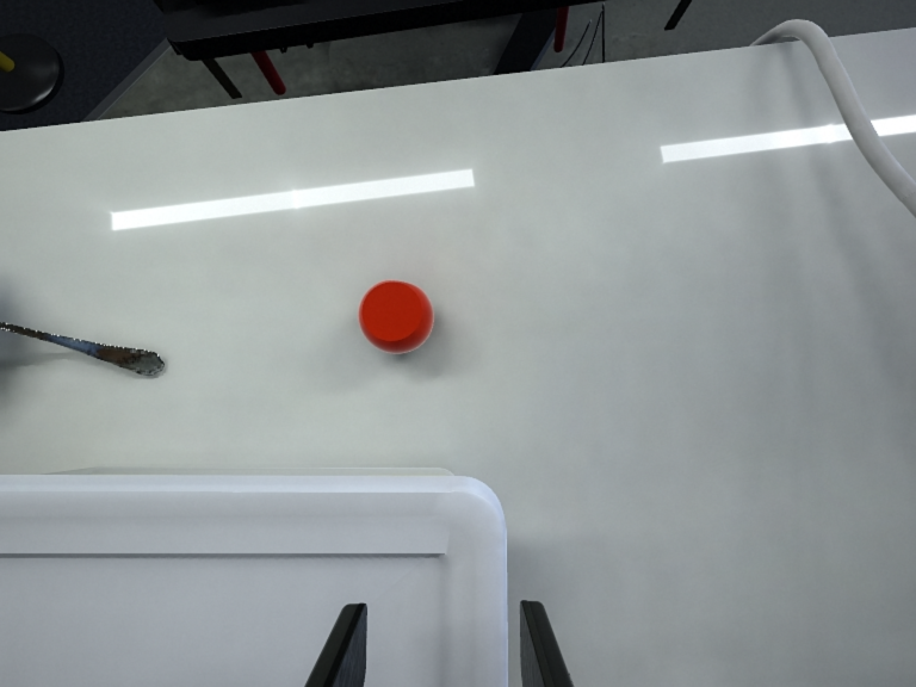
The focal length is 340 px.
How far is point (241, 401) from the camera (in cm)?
27.3
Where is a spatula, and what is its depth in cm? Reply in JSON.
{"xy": [150, 366], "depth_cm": 27.0}
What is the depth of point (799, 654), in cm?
25.7
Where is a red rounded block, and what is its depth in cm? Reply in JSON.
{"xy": [406, 314], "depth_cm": 23.8}
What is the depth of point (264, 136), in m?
0.297
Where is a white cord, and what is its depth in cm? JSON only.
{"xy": [907, 190], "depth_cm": 24.3}
